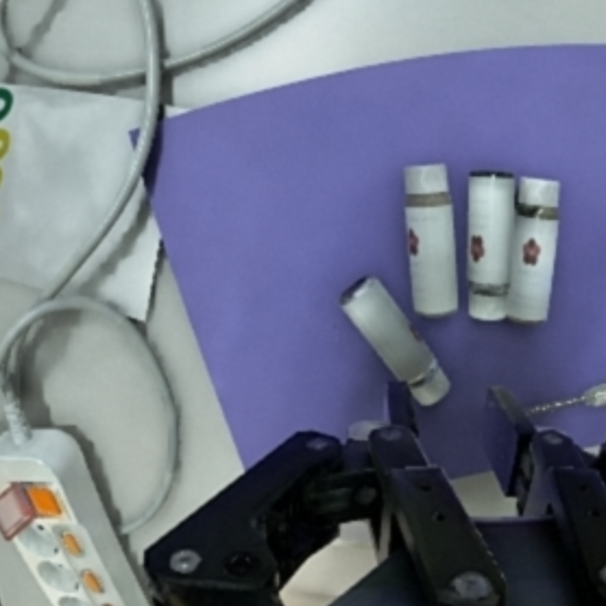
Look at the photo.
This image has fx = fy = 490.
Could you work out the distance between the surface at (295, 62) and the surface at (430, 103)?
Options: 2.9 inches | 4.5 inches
2.9 inches
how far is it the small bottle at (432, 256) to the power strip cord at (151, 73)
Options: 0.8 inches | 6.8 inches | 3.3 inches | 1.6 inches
6.8 inches
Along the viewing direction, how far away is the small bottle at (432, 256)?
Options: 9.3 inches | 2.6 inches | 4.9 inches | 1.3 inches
9.3 inches
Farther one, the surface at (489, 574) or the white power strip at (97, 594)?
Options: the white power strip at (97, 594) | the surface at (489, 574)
the white power strip at (97, 594)
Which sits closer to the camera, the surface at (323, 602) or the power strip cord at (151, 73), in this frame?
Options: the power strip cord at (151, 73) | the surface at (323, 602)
the power strip cord at (151, 73)
